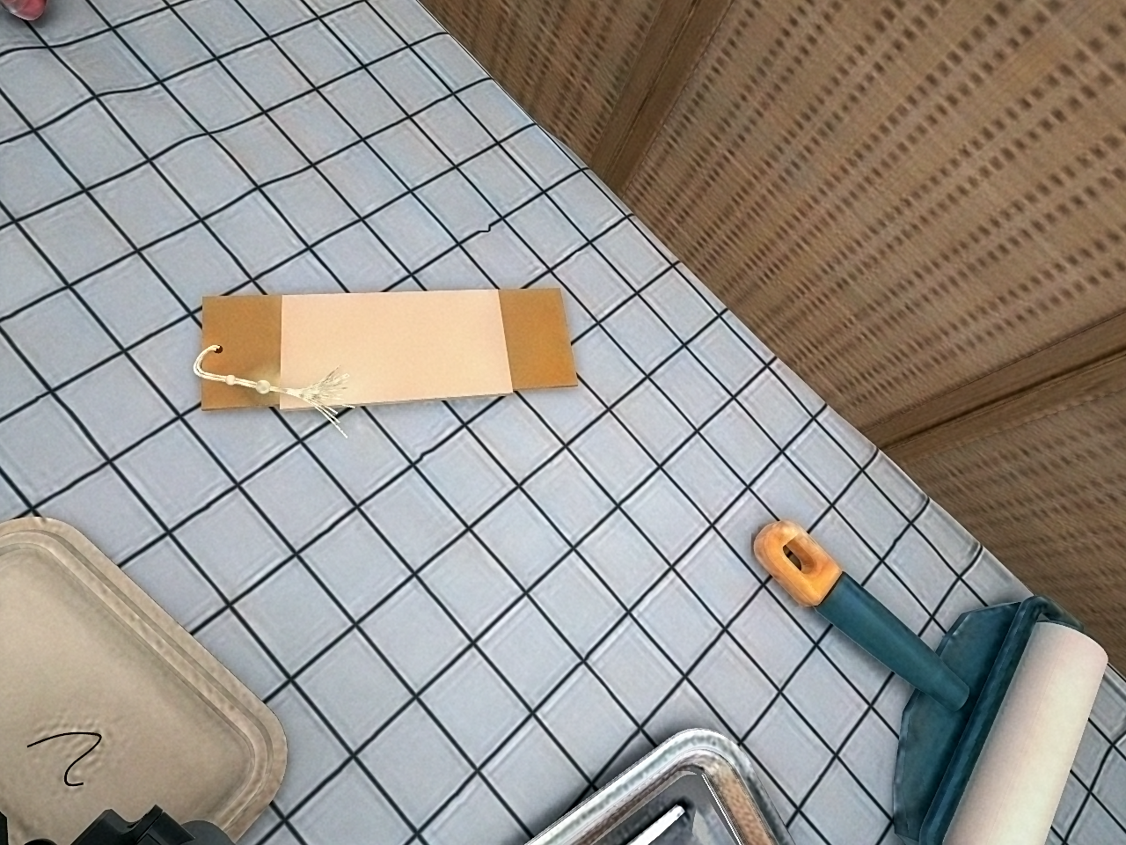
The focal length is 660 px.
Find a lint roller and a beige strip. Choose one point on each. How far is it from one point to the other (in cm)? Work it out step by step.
Lint roller: pixel (1000, 730), depth ~ 38.2 cm
Beige strip: pixel (288, 338), depth ~ 36.9 cm
Gap in the image plane ~ 46.6 cm
Depth gap = 38.2 - 36.9 = 1.3 cm
Distance = sqrt(gap in the image plane**2 + depth gap**2) = sqrt(46.6**2 + 1.3**2) = 46.6 cm
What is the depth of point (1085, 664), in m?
0.390
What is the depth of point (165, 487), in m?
0.335
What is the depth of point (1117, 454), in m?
0.645
